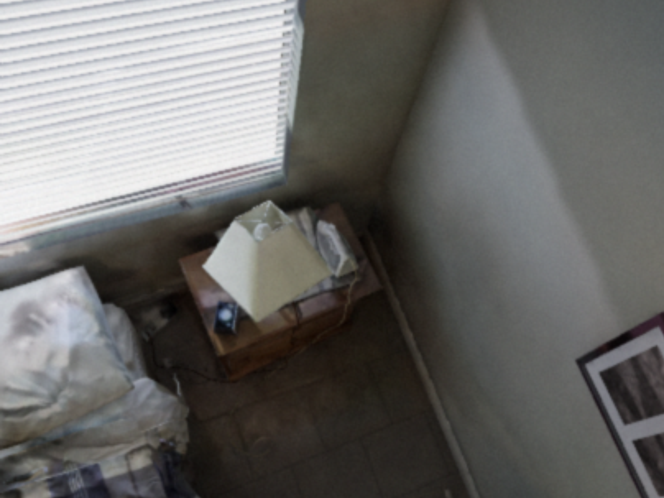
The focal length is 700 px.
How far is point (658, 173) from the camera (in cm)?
139.6
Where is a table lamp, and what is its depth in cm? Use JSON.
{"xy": [244, 252], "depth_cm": 209.0}
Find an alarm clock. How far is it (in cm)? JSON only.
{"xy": [222, 319], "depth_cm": 240.3}
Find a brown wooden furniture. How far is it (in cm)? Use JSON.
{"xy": [313, 327], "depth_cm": 291.8}
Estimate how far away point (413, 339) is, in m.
3.206
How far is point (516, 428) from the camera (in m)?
2.421
